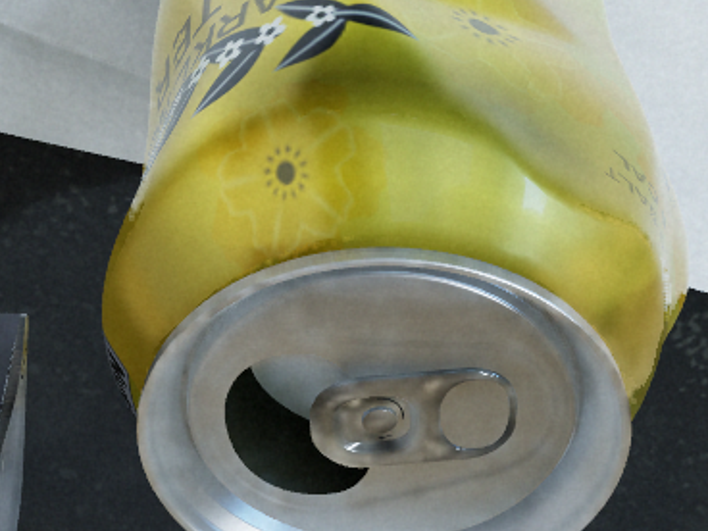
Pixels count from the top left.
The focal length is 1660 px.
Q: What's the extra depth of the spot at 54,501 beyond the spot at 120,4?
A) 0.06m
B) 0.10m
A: A
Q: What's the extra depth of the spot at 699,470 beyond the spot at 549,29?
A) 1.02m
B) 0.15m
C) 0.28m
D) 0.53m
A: B
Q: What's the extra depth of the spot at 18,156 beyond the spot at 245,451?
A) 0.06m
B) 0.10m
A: B
